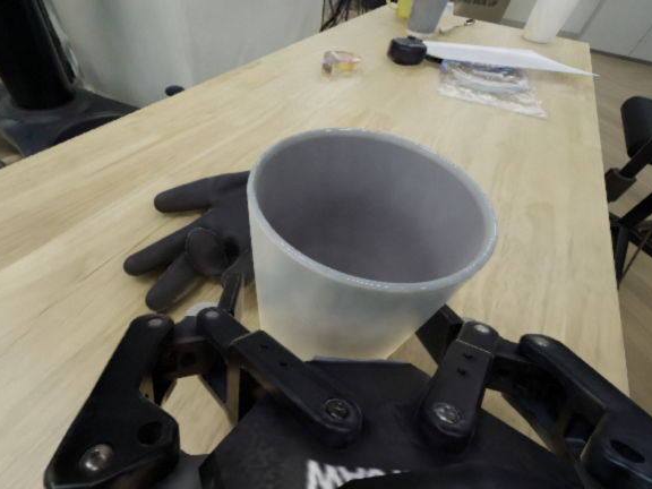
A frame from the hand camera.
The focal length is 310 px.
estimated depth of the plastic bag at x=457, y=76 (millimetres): 554
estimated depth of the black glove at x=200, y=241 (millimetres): 209
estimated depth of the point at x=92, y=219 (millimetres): 237
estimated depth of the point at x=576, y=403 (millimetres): 102
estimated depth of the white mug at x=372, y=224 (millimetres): 168
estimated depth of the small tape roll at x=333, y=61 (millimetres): 502
